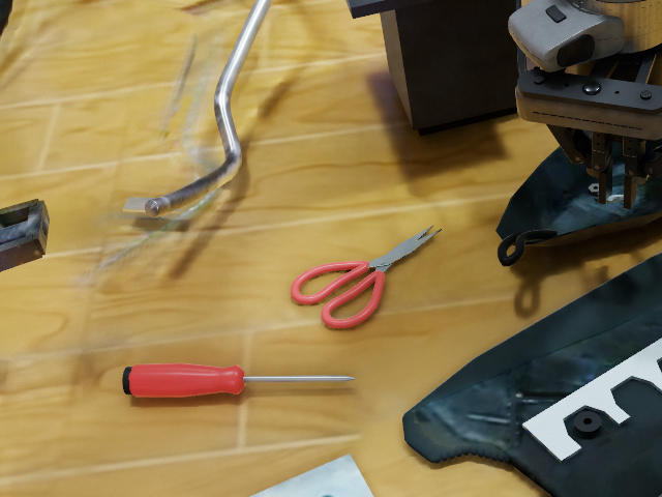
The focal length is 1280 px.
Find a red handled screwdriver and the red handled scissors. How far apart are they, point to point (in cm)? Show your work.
Red handled screwdriver: at (200, 378), depth ~ 111.1 cm
Red handled scissors: at (360, 269), depth ~ 121.9 cm
Difference in the image plane ~ 16.5 cm
Depth difference = 121.9 - 111.1 = 10.8 cm
Distance = sqrt(difference in the image plane**2 + depth difference**2) = sqrt(16.5**2 + 10.8**2) = 19.7 cm
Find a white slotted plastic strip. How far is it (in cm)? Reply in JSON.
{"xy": [555, 416], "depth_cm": 103.4}
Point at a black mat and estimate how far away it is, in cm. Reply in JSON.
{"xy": [533, 361], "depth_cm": 109.0}
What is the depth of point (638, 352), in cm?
107.5
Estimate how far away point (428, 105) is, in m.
1.355
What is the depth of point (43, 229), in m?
1.101
